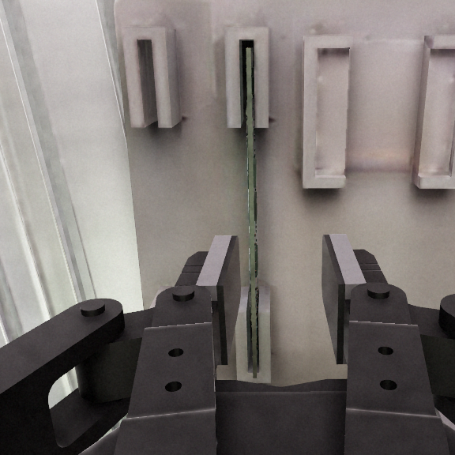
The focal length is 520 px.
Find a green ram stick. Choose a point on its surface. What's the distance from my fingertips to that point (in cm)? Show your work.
Where the fingertips would meet: at (280, 273), depth ≈ 15.4 cm
Green ram stick: at (252, 163), depth ≈ 19.0 cm
Forward = object depth - fingertip depth = 19.0 - 15.4 = 3.6 cm
Right of the fingertips ≈ -1.0 cm
Down from the fingertips ≈ -3.7 cm
Total distance = sqrt(forward^2 + right^2 + down^2) = sqrt(3.6^2 + (-1.0)^2 + (-3.7)^2) = 5.3 cm
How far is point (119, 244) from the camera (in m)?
0.24
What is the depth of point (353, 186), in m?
0.22
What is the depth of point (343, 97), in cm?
20.2
